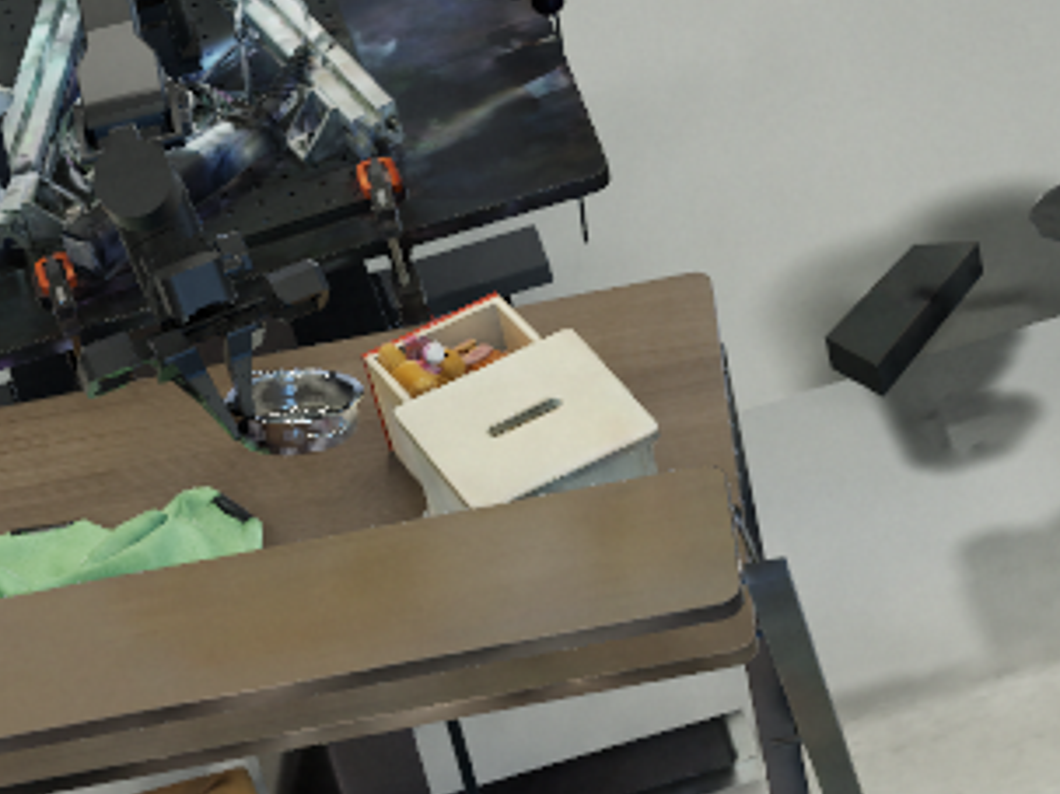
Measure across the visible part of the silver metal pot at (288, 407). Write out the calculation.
Real size ~ 9.0 cm
Edges: (230, 412), (355, 412)
Size in the image = 355 - 230 = 125 px
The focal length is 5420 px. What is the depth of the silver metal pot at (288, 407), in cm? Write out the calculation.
Depth = focal length * real size / size in the image = 5420 * 9.0 / 125 = 390.2 cm
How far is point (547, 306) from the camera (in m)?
4.190
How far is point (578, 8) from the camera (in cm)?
573.6
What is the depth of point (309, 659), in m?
3.744
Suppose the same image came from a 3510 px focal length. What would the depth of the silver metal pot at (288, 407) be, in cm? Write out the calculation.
Depth = focal length * real size / size in the image = 3510 * 9.0 / 125 = 252.7 cm
